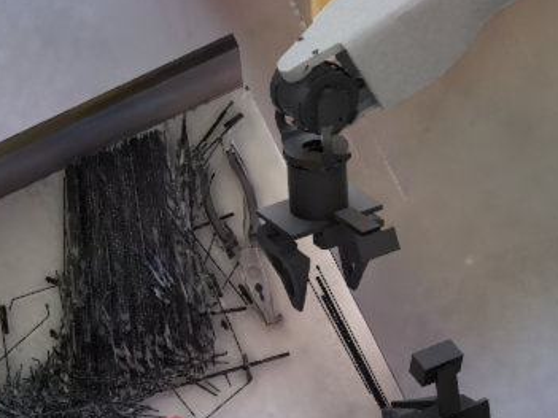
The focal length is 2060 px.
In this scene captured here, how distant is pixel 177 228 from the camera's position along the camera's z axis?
2.12 m

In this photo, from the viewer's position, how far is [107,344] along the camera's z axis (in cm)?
208.2

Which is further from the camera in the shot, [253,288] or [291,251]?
[253,288]

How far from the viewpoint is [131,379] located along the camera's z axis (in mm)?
2072

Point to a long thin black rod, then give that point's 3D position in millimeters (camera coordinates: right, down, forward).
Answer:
[91, 202], at (-193, -7, 2120)

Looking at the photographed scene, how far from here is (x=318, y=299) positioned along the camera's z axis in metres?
2.03

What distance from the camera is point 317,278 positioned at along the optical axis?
6.686 ft

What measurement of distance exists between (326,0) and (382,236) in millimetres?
1058

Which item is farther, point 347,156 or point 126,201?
point 126,201

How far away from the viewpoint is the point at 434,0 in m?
1.87

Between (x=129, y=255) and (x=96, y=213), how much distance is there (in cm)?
5.5

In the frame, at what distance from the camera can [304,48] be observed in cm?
188.2

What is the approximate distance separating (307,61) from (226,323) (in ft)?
1.15

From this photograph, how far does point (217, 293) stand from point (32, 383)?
0.21 metres

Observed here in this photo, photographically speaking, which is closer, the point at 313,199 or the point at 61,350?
the point at 313,199

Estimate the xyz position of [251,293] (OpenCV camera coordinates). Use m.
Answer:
(-0.028, 0.086, 2.101)

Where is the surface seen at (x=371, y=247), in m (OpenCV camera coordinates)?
(0.084, 0.035, 1.884)

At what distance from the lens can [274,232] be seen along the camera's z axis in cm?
196.6
